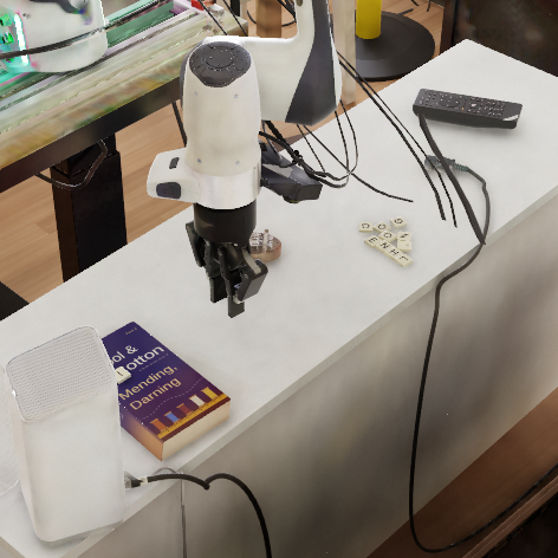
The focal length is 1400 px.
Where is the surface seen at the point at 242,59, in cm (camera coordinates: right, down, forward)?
(-3.9, -24.0, 152.7)

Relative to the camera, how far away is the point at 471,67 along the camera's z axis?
2301 mm

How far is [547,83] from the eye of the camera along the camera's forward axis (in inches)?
89.12

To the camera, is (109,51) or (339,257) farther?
(109,51)

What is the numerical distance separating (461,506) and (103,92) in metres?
0.932

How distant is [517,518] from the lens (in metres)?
2.341

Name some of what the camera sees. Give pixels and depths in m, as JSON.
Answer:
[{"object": "black remote control", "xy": [493, 116], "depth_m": 2.132}, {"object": "purple paperback book", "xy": [167, 391], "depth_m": 1.669}, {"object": "white router", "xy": [69, 414], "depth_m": 1.409}]

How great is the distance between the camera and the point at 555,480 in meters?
2.415

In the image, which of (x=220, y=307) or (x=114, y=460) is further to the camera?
(x=220, y=307)

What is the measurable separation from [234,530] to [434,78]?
0.862 metres

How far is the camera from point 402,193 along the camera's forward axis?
2.030 meters

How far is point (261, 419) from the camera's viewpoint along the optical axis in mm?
1722

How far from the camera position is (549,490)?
7.866 ft

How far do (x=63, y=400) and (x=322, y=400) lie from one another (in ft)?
1.603

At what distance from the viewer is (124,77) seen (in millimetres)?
2070

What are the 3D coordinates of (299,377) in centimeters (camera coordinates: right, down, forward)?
(2.5, 12.1, 173.1)

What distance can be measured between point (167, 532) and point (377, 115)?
813 millimetres

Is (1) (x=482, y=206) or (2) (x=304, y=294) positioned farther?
(1) (x=482, y=206)
